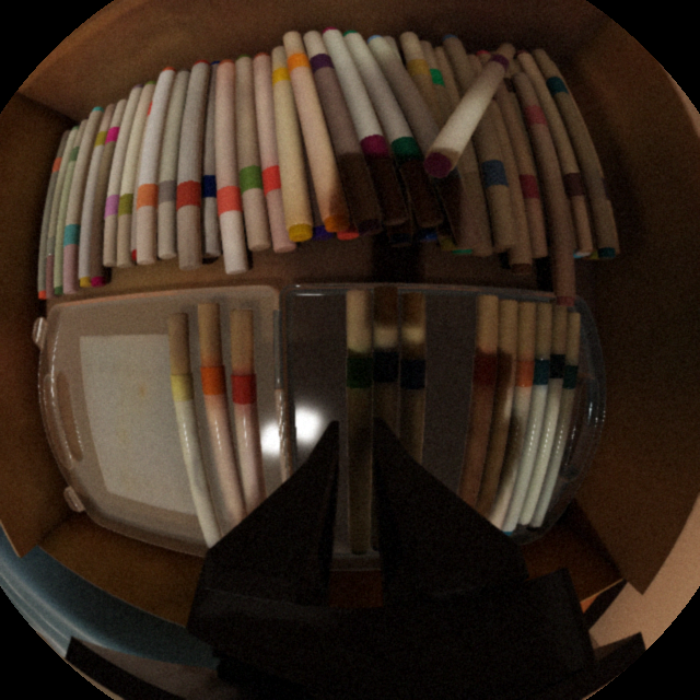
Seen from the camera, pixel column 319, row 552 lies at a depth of 8.1 cm.
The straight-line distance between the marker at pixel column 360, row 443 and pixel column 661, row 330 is 14.9 cm.
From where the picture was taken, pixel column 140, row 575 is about 9.5 cm away.
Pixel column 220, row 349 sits 11.2 cm from the camera.
